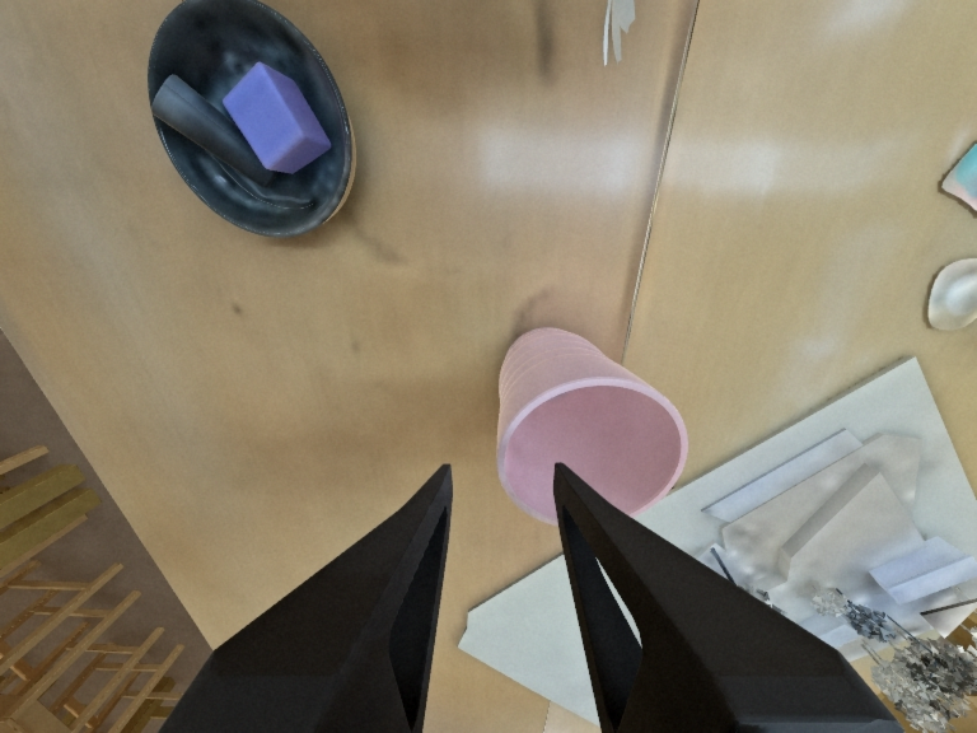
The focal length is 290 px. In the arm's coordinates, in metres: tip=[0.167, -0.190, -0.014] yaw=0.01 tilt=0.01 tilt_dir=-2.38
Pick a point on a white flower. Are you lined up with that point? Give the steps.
White flower: pixel (627, 6)
Spot straight below the gripper: (502, 461)
Gap right in the picture ≈ 0.047 m
Gap up in the picture ≈ 0.158 m
Picture right, in the arm's axes = (cos(yaw), sin(yaw)) = (cos(0.01), sin(0.01)) = (1.000, 0.010)
Picture up, in the arm's axes = (-sin(yaw), cos(yaw)) = (-0.010, 1.000)
Move = gap right × picture right + gap up × picture up = 0.047 × (1.000, 0.010) + 0.158 × (-0.010, 1.000) = (0.045, 0.158) m
Target = tip + move = (0.167, -0.190) + (0.045, 0.158) = (0.212, -0.032) m
Distance to move = √(0.045² + 0.158²) = 0.164 m
Lined up (within 0.02 m)? 0.164 ≥ 0.02, so no
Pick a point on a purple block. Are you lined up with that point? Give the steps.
Purple block: pixel (285, 121)
Spot straight below the gripper: (502, 461)
Gap right in the picture ≈ -0.096 m
Gap up in the picture ≈ 0.136 m
Picture right, in the arm's axes = (cos(yaw), sin(yaw)) = (cos(0.01), sin(0.01)) = (1.000, 0.010)
Picture up, in the arm's axes = (-sin(yaw), cos(yaw)) = (-0.010, 1.000)
Move = gap right × picture right + gap up × picture up = -0.096 × (1.000, 0.010) + 0.136 × (-0.010, 1.000) = (-0.097, 0.135) m
Target = tip + move = (0.167, -0.190) + (-0.097, 0.135) = (0.070, -0.055) m
Distance to move = √((-0.097)² + 0.135²) = 0.166 m
Lined up (within 0.02 m)? 0.166 ≥ 0.02, so no
